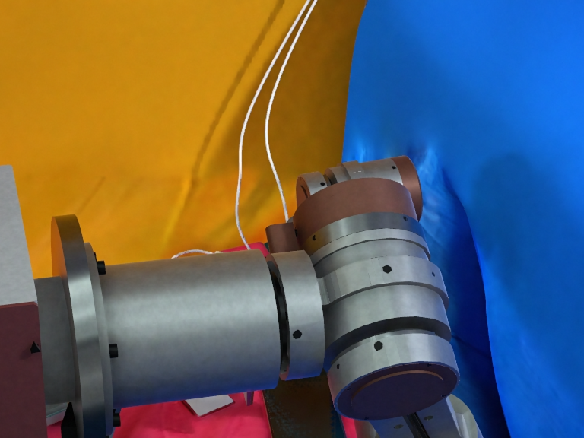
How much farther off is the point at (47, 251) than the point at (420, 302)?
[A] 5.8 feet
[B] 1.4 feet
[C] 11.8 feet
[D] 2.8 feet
D
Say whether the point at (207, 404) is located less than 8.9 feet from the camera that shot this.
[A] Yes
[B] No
A
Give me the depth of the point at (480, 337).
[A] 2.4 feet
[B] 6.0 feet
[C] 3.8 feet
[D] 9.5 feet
B
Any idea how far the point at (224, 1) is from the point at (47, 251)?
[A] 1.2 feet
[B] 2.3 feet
A
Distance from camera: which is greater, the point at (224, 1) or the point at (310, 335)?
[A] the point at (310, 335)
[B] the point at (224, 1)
B
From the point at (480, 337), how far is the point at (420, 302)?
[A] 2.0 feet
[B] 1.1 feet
A
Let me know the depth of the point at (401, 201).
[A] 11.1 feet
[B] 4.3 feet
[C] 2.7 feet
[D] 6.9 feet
B
